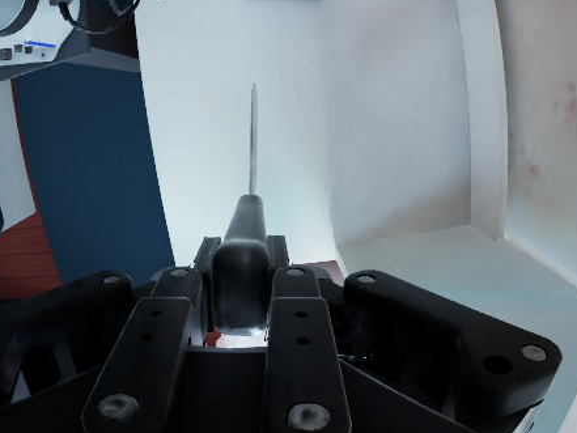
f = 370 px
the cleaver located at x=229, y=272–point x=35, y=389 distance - 6.4 centimeters
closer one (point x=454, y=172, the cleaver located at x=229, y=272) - the cleaver located at x=229, y=272
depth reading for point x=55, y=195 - 132.5 centimeters
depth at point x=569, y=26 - 33.8 centimeters
